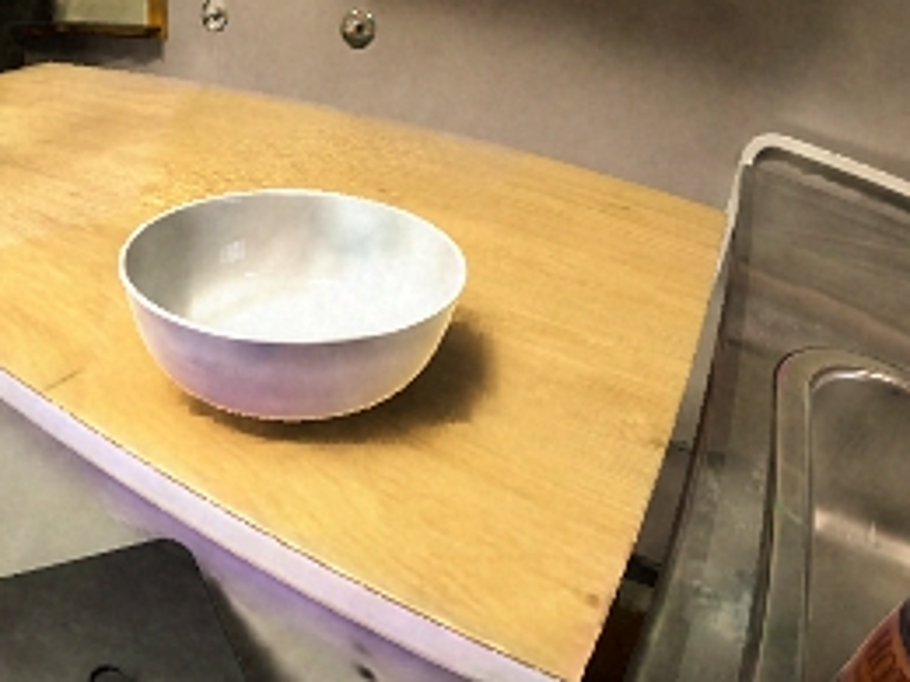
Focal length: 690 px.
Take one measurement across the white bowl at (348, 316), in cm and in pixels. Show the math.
True span ~ 14.5 cm
Opposite edges: (130, 304), (454, 304)
Span in pixels = 454 - 130 = 324 px
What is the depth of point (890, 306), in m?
0.576
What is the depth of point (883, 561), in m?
0.469
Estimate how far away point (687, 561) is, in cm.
28.3
